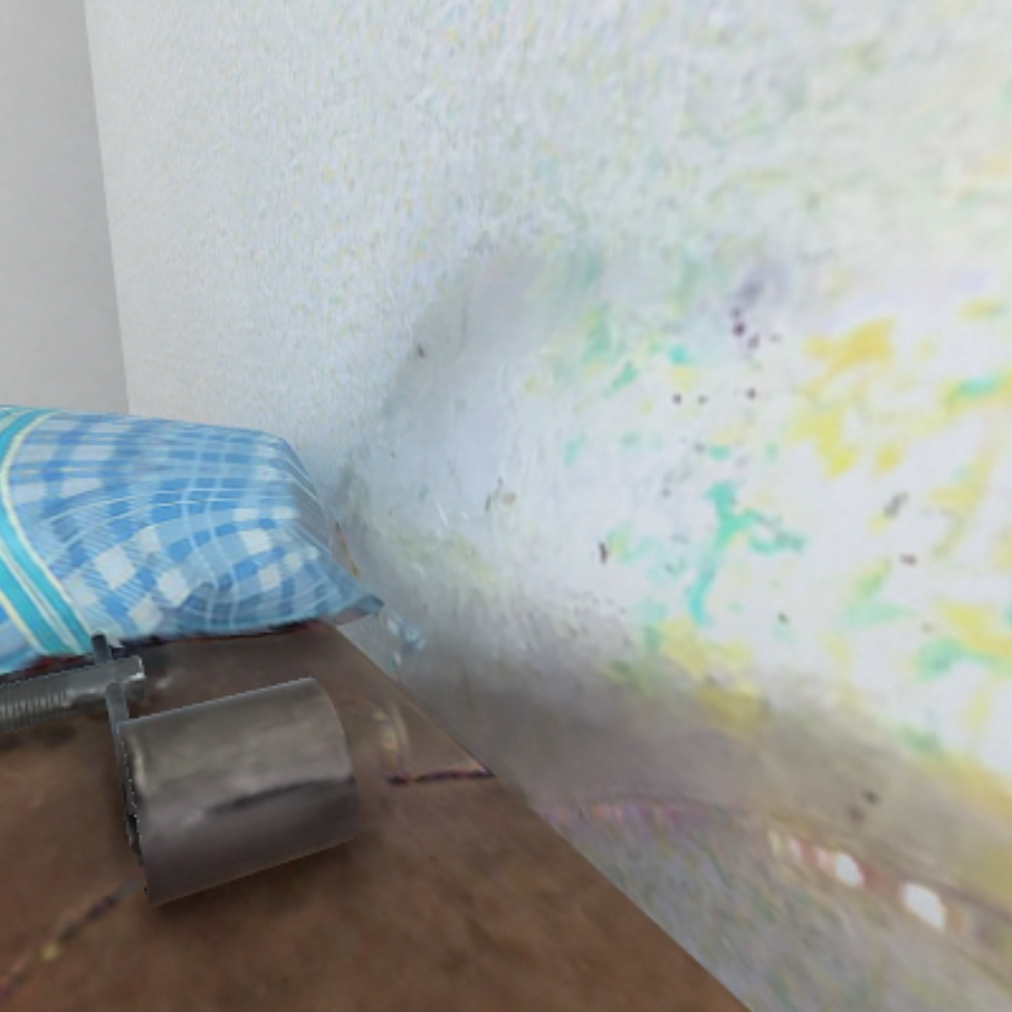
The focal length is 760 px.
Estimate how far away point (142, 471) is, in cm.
32.2
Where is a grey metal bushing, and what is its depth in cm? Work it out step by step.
Location: (274, 780)
Opposite edges: (136, 814), (351, 763)
Size in the image = √((351 - 136)² + (814 - 763)²) = 221 px
True size ≈ 5.1 cm
Distance = focal length · true size / size in the image = 760 · 5.1 / 221 = 17.5 cm
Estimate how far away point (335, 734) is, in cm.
19.4
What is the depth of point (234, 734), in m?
0.19
